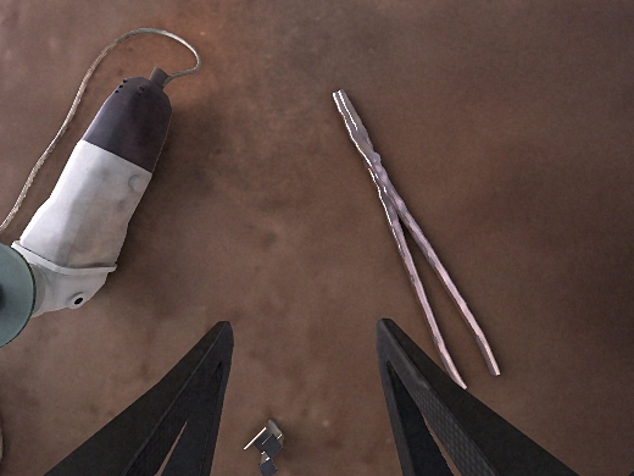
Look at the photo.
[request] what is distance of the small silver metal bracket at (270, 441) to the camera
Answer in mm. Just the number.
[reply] 228
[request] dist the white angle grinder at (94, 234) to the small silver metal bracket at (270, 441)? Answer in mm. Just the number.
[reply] 275
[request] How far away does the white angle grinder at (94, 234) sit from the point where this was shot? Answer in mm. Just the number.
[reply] 204
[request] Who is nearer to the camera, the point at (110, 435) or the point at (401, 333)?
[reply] point at (110, 435)
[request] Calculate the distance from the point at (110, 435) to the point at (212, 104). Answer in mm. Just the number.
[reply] 320
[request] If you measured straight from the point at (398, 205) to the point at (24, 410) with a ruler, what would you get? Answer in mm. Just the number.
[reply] 500
